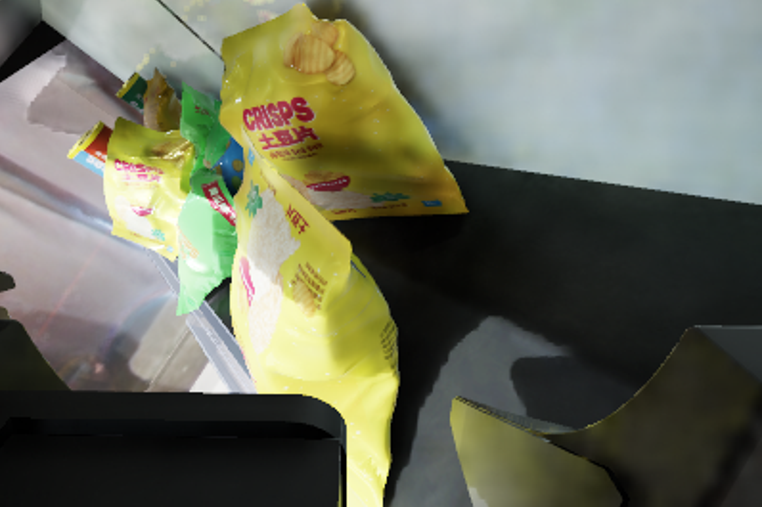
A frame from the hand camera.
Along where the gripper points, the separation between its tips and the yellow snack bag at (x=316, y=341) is 6.4 centimetres.
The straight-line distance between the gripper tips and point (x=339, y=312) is 6.3 centimetres.
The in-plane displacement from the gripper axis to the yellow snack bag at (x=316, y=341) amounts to 1.8 centimetres to the left and 2.8 centimetres down.
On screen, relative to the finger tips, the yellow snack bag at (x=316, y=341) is higher.
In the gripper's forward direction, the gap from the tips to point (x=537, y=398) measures 8.0 centimetres.
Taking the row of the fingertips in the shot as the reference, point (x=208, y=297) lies above it.
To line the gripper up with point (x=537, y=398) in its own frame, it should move 11.3 centimetres to the right and 8.6 centimetres down.
